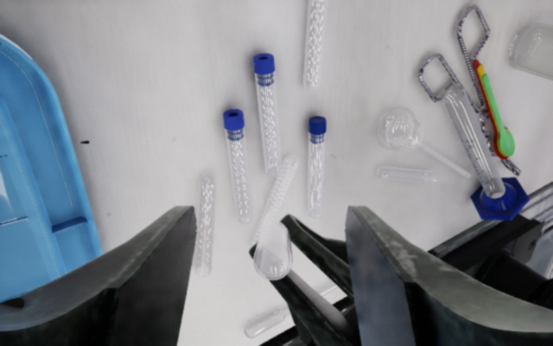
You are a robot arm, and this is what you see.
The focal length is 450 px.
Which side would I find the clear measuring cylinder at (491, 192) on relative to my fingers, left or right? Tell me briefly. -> The clear measuring cylinder at (491, 192)? right.
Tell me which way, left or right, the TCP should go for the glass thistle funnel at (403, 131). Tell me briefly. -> Looks like right.
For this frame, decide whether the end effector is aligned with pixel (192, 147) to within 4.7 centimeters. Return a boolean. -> false
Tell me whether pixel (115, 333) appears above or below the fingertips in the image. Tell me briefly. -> Pixel (115, 333) appears below the fingertips in the image.
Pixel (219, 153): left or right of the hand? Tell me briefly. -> Left, as far as I can tell.
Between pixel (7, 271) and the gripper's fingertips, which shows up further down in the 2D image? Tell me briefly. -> In the 2D image, pixel (7, 271) appears further down.
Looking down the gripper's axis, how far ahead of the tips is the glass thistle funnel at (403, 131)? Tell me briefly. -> About 18.2 centimeters along the axis.
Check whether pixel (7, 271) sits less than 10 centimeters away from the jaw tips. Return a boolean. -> false
